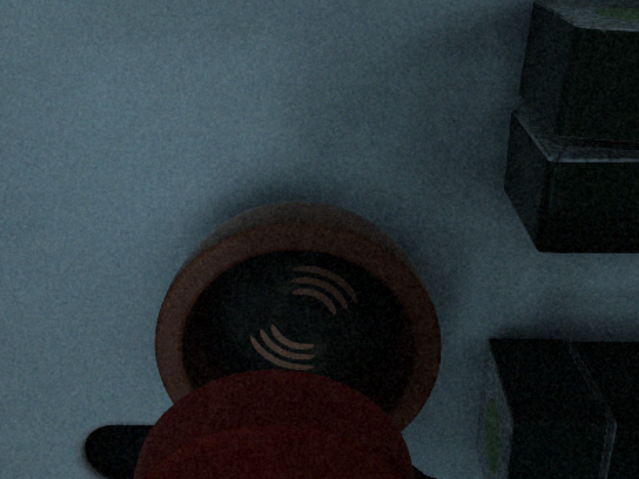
Point column 44, row 409 vs the sushi roll at pixel column 573, row 77: how much deeper into the scene is the first, in centimeters?
7.8
Point column 265, row 346 vs point column 592, row 62: how much deeper into the scene is the first, in centimeters?
5.5
Point column 435, row 420 vs the green block at pixel column 543, row 406: how much deeper into the scene is the first, in centimeters?
4.2
Point column 215, row 183 vs point column 535, row 176: how much deeper into the scene is the first, in centimeters?
3.2
Tell me the distance from the viewpoint to point column 481, row 18. Answer in centimeters.
18.2
